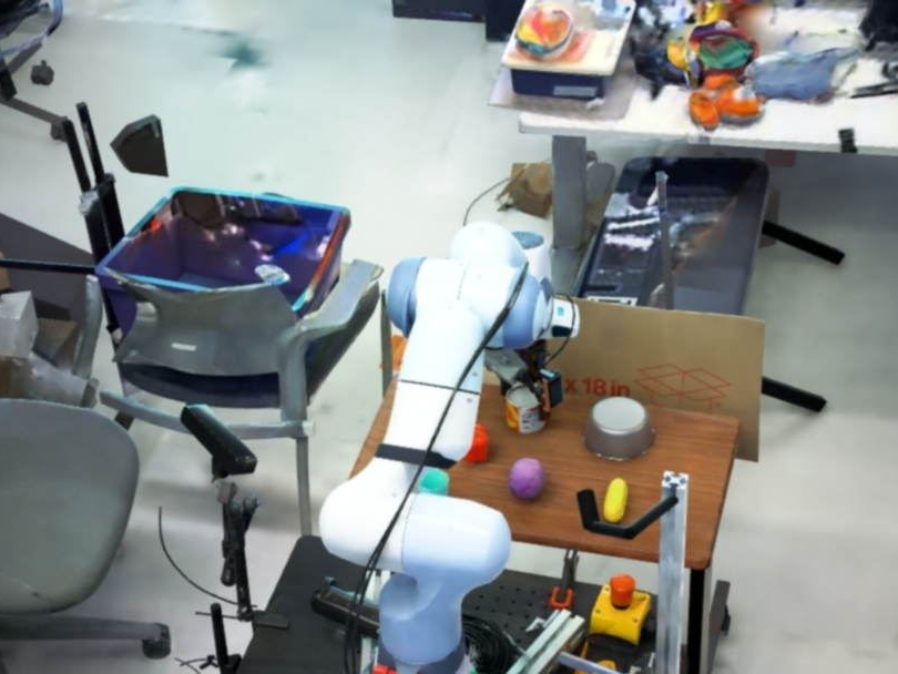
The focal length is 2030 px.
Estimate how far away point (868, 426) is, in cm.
445.9
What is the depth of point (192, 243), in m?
4.217
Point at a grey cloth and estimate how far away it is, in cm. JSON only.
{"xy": [771, 79], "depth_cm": 435.5}
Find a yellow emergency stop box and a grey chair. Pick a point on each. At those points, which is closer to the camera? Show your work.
Yellow emergency stop box: pixel (613, 605), depth ≈ 299.2 cm
Grey chair: pixel (195, 327), depth ≈ 368.7 cm
Comparison: 299.2 < 368.7
Closer to the camera: yellow emergency stop box
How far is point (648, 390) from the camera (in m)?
3.429
